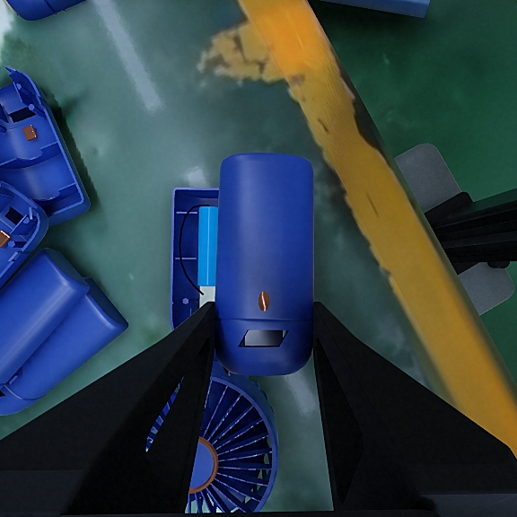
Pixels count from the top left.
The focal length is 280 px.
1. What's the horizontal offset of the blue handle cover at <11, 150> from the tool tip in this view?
Left: 164mm
